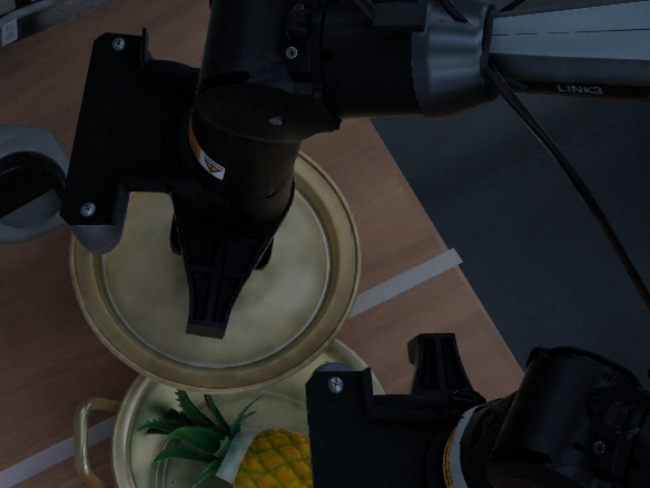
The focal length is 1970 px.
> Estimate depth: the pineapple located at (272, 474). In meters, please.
Looking through the camera, the pineapple located at (272, 474) is about 1.15 m away.
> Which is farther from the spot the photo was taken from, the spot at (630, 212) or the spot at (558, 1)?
Between the spot at (630, 212) and the spot at (558, 1), the more distant from the lens is the spot at (630, 212).
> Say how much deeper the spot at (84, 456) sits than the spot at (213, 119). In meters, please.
The extra depth of the spot at (84, 456) over the spot at (213, 119) is 0.19 m.
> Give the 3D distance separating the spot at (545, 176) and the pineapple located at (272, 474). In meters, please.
The actual distance between the spot at (545, 176) and the pineapple located at (272, 474) is close to 1.03 m.
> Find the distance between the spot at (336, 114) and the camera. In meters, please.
The estimated depth of the spot at (336, 114) from the camera is 0.90 m.
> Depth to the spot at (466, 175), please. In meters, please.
The camera is separated from the spot at (466, 175) by 2.04 m.
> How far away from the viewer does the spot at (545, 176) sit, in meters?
The estimated depth of the spot at (545, 176) from the camera is 2.12 m.
